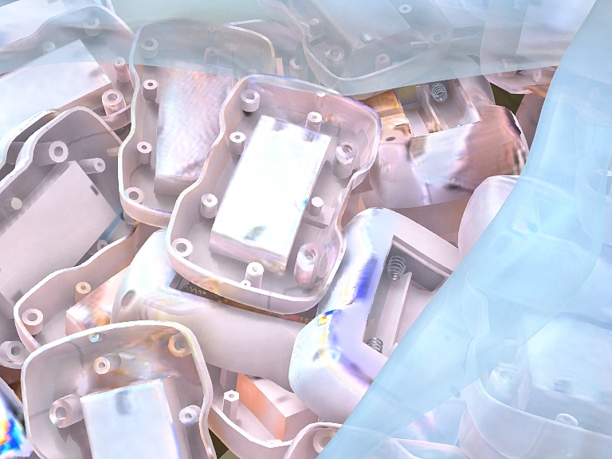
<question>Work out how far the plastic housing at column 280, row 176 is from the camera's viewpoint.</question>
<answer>326 mm.</answer>
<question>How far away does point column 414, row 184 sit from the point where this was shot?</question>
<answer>325 mm.</answer>
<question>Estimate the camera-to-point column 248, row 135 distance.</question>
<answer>350 mm.</answer>
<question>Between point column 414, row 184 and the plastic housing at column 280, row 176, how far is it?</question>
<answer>45 mm.</answer>
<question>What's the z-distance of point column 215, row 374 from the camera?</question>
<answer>319 mm.</answer>
